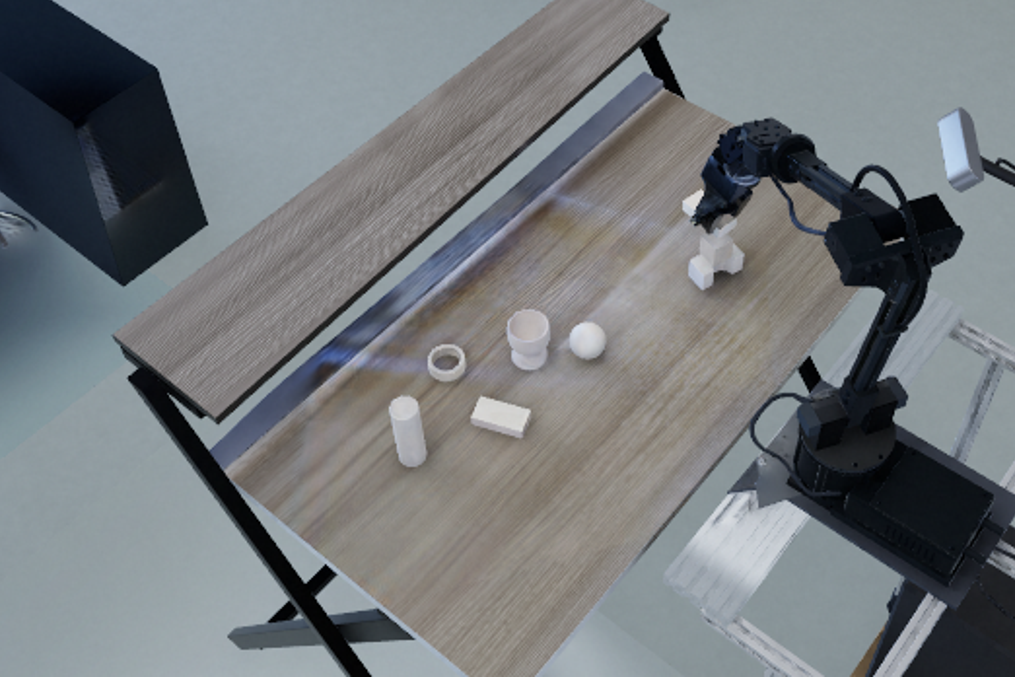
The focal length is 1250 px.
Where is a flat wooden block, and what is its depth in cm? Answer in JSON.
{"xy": [494, 413], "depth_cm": 137.9}
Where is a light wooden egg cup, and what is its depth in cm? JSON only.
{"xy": [522, 323], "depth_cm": 143.1}
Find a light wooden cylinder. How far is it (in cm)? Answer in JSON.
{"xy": [407, 413], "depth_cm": 128.8}
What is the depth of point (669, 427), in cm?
138.2
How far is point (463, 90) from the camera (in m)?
1.56
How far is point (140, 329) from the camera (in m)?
1.31
